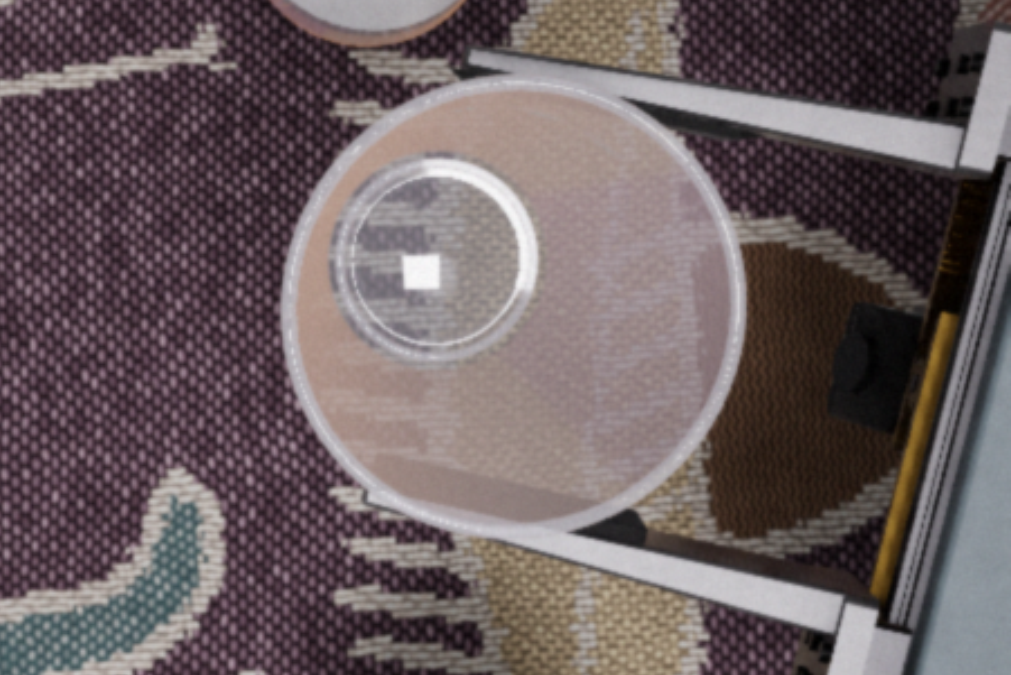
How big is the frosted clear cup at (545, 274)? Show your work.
Actual size ≈ 8.0 cm
Edge pixels: (347, 472), (679, 141)
Apparent size = √((679 − 347)² + (472 − 141)²) = 469 px
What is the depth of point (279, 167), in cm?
67.3
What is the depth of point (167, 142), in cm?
67.3
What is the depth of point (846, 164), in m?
0.675
